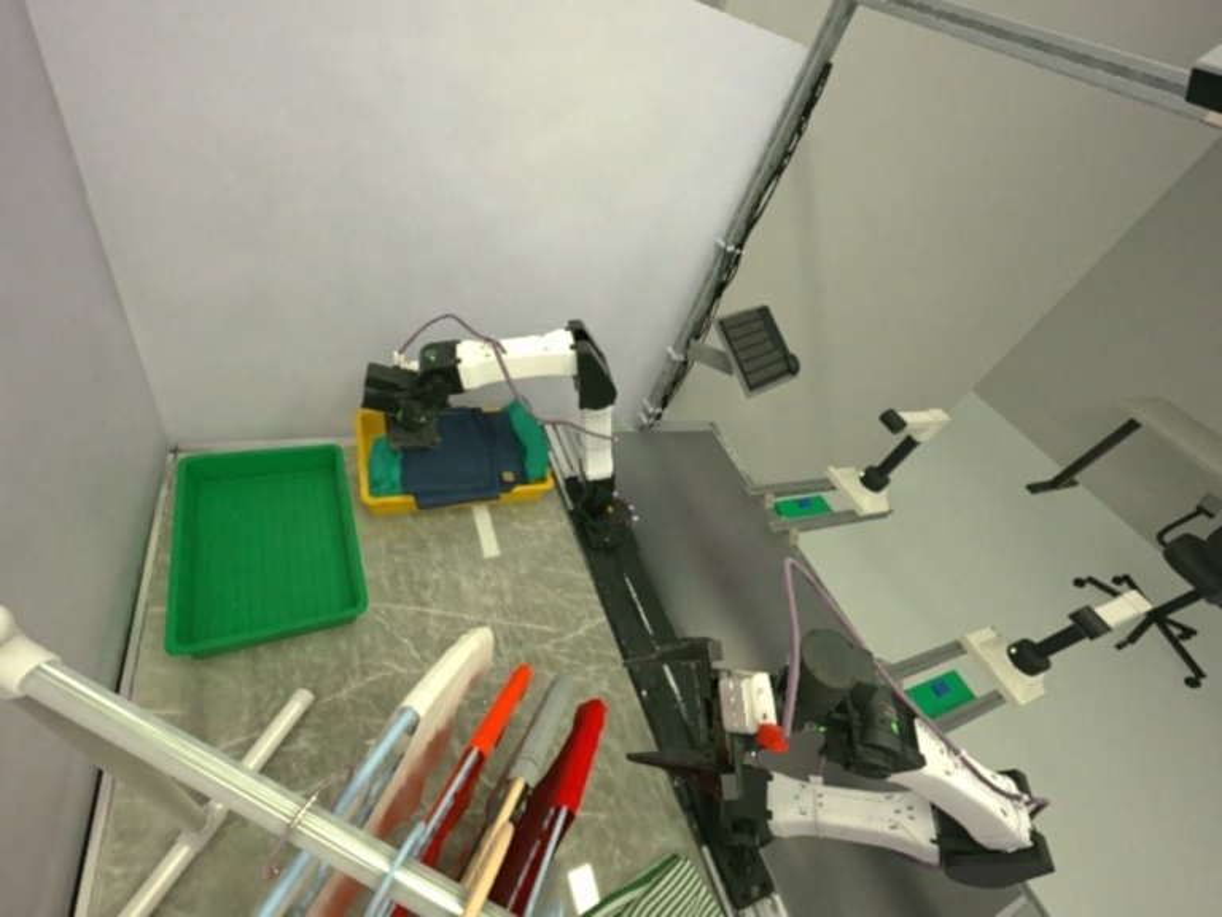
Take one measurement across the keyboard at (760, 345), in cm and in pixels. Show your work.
True size ~ 17.9 cm
Endpoints: (745, 312), (776, 380)
Apparent size = sqrt((776 - 745)**2 + (380 - 312)**2) = 75 px
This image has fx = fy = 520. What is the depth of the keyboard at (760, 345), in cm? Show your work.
Depth = focal length * true size / apparent size = 520 * 17.9 / 75 = 124.1 cm
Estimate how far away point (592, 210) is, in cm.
97.9
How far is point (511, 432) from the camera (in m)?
1.183
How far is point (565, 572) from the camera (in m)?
1.051
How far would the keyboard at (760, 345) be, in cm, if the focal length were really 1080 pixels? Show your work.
Depth = focal length * true size / apparent size = 1080 * 17.9 / 75 = 257.8 cm
